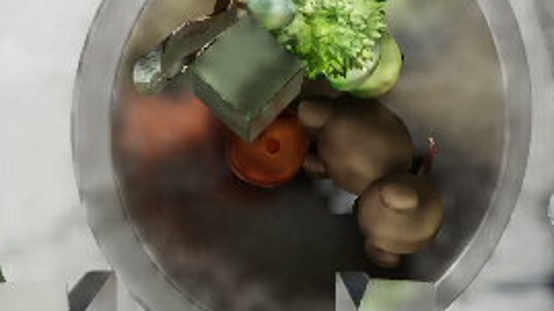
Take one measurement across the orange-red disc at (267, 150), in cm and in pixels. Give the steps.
Physical span ≈ 3.3 cm
Edge pixels: (228, 163), (307, 138)
Apparent span = √((307 − 228)² + (163 − 138)²) = 83 px
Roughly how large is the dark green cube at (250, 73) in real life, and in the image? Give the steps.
Physical span ≈ 3.7 cm
Edge pixels: (212, 112), (280, 43)
Apparent span = √((280 − 212)² + (112 − 43)²) = 97 px
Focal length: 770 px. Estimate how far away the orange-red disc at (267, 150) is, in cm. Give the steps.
Depth = focal length × physical span / apparent span = 770 × 3.3 / 83 = 30.6 cm
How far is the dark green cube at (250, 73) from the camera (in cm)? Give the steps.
Depth = focal length × physical span / apparent span = 770 × 3.7 / 97 = 29.4 cm
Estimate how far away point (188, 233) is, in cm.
28.7
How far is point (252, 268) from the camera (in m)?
0.29
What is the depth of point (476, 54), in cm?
28.2
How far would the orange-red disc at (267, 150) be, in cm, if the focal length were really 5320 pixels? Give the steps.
Depth = focal length × physical span / apparent span = 5320 × 3.3 / 83 = 211.5 cm
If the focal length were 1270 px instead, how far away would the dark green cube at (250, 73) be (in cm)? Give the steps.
Depth = focal length × physical span / apparent span = 1270 × 3.7 / 97 = 48.4 cm
